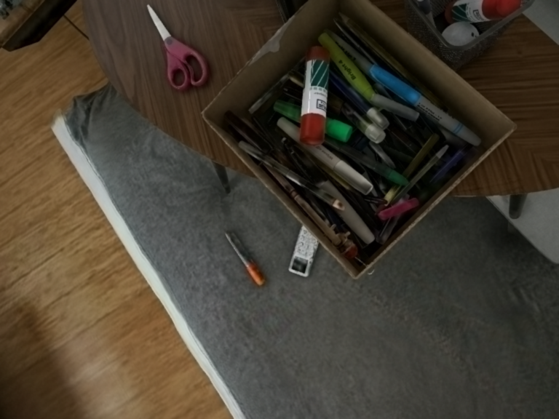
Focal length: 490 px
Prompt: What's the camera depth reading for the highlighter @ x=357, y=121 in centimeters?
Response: Roughly 52.3 cm

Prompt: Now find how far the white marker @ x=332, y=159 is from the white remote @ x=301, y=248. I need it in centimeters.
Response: Roughly 54.9 cm

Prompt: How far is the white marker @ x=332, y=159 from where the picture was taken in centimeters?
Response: Roughly 51.7 cm

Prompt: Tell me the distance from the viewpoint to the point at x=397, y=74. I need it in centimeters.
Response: Roughly 53.5 cm

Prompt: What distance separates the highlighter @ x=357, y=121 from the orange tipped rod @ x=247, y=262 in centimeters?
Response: Roughly 60.4 cm

